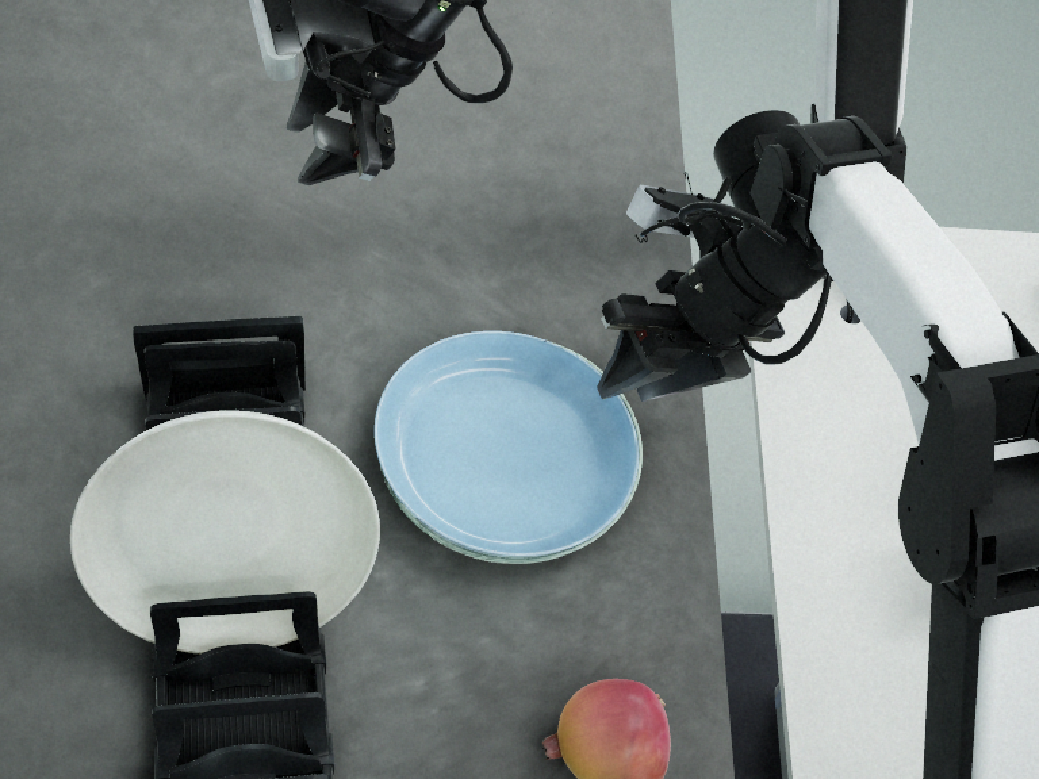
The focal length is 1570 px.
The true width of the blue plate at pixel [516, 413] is eight inches.
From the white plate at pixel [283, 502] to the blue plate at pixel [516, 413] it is nine inches.
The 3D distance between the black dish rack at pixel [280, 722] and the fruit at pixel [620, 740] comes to nine inches.
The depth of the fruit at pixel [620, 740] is thirty-nine inches.
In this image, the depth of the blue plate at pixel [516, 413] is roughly forty-seven inches.
